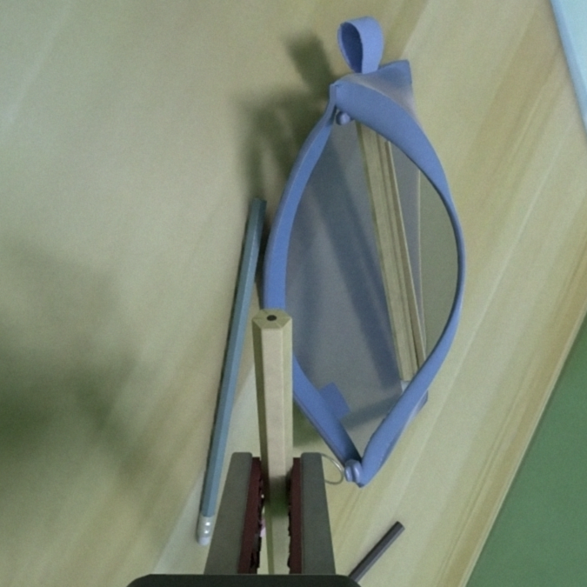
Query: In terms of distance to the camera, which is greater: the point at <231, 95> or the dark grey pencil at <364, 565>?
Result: the dark grey pencil at <364, 565>
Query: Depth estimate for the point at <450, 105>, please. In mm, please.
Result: 295 mm
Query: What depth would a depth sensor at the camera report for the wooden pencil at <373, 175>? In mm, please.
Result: 216 mm
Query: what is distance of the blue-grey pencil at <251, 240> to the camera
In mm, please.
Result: 230 mm
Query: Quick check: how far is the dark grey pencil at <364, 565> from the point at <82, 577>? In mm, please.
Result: 201 mm
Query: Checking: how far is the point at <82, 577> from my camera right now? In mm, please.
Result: 222 mm
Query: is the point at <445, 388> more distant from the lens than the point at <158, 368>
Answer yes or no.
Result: yes
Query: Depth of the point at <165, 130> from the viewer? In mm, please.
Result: 204 mm
